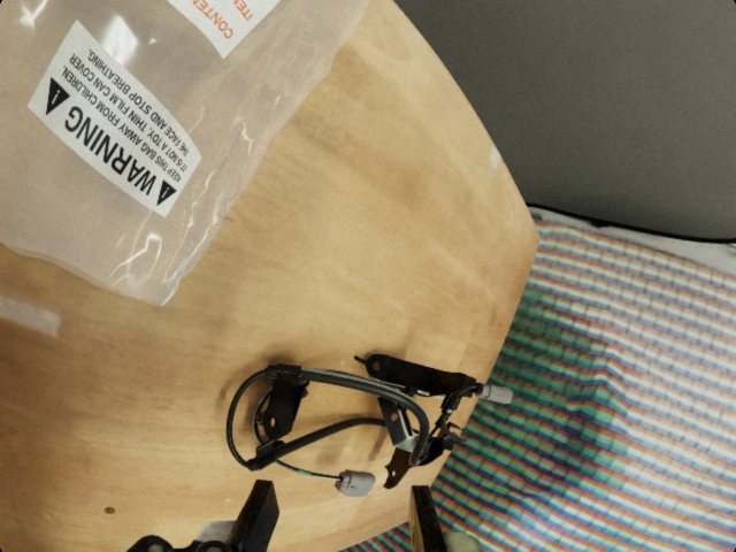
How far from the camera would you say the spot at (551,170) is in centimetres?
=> Close to 66.9 cm.
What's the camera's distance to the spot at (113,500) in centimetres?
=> About 13.1 cm from the camera.
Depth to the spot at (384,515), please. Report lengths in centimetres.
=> Approximately 40.6 cm.
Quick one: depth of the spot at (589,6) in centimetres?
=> 25.2 cm from the camera.
